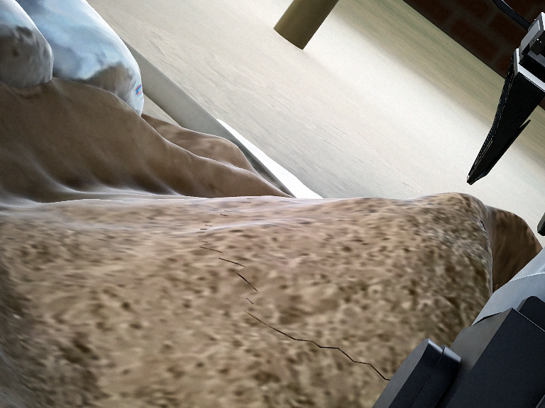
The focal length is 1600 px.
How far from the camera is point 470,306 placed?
99.7cm

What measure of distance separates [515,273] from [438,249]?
15.4 centimetres

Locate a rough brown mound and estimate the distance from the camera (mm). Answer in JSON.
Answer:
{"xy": [287, 292], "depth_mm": 980}

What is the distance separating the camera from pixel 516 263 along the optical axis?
3.808ft

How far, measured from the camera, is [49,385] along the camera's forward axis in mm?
877

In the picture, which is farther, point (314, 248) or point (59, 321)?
point (314, 248)

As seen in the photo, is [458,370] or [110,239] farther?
[110,239]

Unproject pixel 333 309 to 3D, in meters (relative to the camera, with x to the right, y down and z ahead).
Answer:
(0.037, 0.064, 0.972)

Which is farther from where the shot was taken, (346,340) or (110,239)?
(110,239)

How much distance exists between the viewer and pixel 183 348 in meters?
0.93

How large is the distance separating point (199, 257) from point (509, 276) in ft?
0.88

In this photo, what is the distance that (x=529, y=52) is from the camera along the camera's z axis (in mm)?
926

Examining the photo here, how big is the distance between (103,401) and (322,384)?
12.8 cm

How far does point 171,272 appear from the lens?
0.99m

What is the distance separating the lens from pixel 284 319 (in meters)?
0.96

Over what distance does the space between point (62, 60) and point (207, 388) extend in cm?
56.2

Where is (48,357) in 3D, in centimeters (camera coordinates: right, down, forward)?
(-12.5, 8.6, 89.8)

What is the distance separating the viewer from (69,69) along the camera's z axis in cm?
139.5
